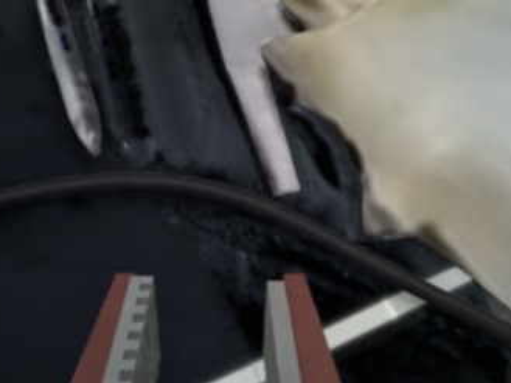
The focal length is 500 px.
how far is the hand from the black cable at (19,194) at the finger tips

~9.7 centimetres.

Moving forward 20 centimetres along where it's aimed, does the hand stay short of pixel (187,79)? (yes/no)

No.

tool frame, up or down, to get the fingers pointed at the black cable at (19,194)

Down.

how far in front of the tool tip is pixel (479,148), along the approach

~7.6 centimetres.

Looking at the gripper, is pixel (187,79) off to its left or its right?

Left.

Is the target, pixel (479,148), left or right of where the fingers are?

Right.

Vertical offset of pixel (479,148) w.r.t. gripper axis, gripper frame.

0.4 centimetres up.

